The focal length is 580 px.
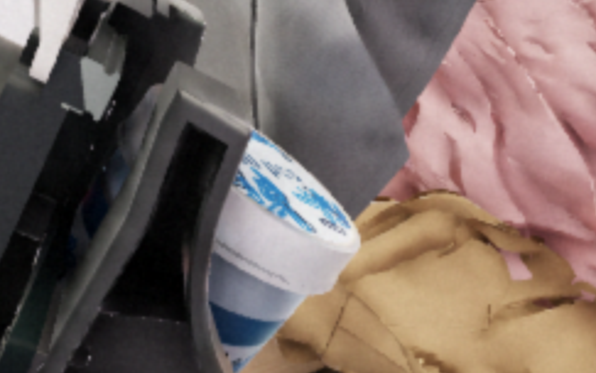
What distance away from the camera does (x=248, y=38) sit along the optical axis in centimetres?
25.9

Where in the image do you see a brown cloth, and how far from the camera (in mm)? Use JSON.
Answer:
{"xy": [450, 371], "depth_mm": 318}

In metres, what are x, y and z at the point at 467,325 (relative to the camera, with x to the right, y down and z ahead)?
(0.091, 0.077, 0.329)

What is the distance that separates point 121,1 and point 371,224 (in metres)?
0.243

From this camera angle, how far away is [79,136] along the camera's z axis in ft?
0.417

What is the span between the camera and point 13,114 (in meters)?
0.091

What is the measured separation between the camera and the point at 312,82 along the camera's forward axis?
186 millimetres

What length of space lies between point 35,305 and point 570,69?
295 mm

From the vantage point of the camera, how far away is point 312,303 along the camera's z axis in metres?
0.299

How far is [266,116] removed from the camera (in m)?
0.215

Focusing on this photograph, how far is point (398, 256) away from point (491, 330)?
6.5 centimetres

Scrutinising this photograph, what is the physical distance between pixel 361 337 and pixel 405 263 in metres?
0.059

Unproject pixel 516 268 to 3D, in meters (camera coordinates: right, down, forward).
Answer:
(0.126, 0.049, 0.357)

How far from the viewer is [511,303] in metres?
0.344

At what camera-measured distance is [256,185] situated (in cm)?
12.6
